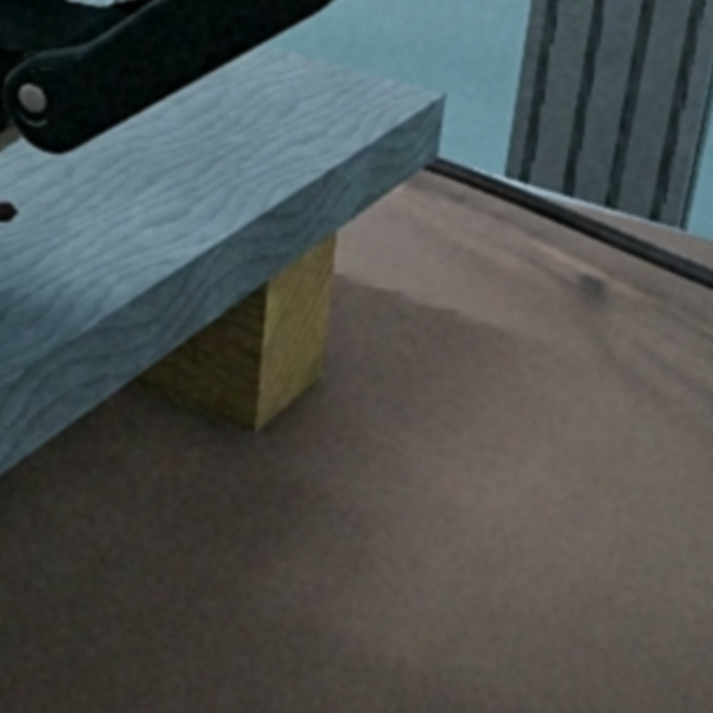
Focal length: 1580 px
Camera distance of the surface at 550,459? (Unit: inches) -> 18 inches.
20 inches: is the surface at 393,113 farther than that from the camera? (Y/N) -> N.
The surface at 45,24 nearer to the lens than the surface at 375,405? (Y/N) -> Y.
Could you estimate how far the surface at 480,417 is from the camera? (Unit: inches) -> 19 inches.
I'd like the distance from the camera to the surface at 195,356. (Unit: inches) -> 18 inches.
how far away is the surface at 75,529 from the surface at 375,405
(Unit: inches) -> 4 inches.
